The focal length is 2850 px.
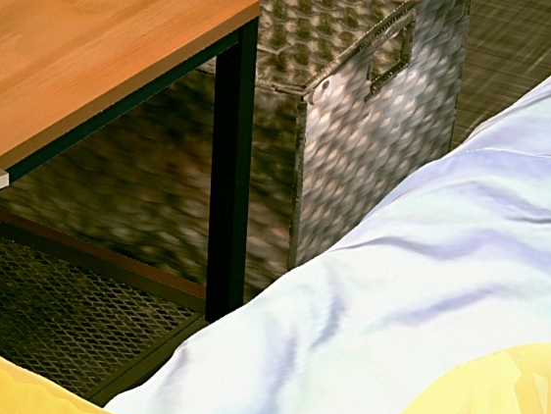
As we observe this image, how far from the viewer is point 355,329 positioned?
2.214 metres

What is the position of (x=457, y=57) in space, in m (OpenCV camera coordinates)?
(0.194, -0.159, 3.045)

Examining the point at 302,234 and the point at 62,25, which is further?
the point at 302,234

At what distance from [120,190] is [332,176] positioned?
0.221 metres

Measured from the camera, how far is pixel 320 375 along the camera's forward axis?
84.49 inches

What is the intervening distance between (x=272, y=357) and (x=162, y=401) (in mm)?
104

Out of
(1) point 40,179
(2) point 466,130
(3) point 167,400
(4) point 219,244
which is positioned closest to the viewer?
(3) point 167,400

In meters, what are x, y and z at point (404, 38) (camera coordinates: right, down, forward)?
(0.132, -0.172, 2.916)

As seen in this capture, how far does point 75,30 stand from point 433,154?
2.059ft

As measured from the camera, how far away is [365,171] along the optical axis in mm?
2920

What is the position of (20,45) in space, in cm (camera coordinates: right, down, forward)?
(-22.6, -14.3, 253.1)

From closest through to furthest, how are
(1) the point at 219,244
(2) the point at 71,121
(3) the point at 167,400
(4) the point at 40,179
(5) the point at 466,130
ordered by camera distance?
(3) the point at 167,400 < (2) the point at 71,121 < (1) the point at 219,244 < (4) the point at 40,179 < (5) the point at 466,130

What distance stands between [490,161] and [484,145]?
0.139ft

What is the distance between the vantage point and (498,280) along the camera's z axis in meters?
2.282

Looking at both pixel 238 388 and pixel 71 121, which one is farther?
pixel 71 121

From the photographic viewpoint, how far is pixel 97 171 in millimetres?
2896

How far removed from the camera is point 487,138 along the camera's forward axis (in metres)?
2.512

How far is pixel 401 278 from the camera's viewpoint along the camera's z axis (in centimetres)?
228.5

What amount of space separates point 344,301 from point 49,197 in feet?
2.494

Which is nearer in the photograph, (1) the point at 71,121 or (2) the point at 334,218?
(1) the point at 71,121

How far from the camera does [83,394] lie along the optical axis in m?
2.676

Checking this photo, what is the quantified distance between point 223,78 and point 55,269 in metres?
0.326

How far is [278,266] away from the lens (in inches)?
111.21
